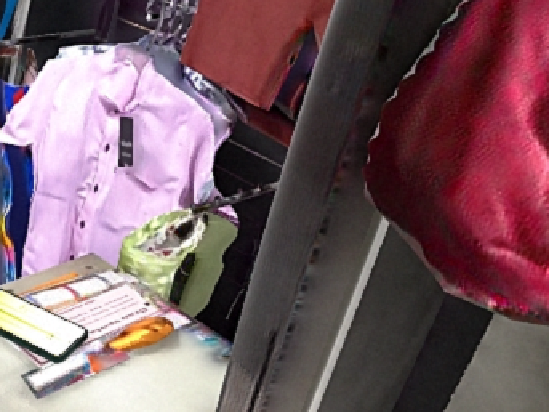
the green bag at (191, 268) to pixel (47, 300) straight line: 22.3 cm
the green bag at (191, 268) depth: 91.2 cm
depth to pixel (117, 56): 111.1 cm
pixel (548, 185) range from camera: 38.1 cm
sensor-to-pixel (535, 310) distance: 40.1 cm
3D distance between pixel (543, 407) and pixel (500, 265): 108.0 cm
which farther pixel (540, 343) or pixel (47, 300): pixel (540, 343)
